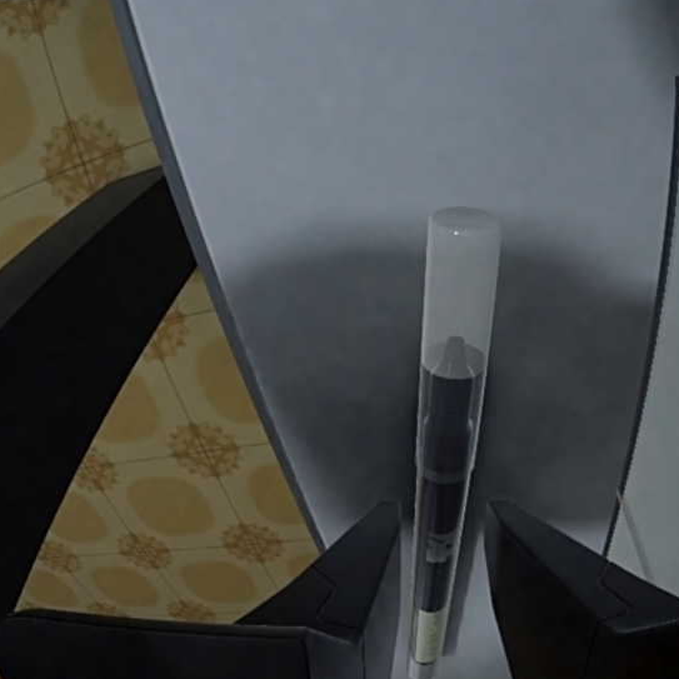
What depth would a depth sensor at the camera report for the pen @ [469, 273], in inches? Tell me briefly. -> 2.8 inches from the camera.
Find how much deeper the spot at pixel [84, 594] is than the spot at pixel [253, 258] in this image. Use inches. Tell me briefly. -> The spot at pixel [84, 594] sits 54.1 inches further back.
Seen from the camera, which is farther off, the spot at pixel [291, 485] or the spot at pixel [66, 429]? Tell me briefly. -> That's the spot at pixel [66, 429].
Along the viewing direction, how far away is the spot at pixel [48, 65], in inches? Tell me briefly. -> About 28.7 inches from the camera.
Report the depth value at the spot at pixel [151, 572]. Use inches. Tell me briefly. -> Depth: 53.6 inches.
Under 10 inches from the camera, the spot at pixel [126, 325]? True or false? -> False.
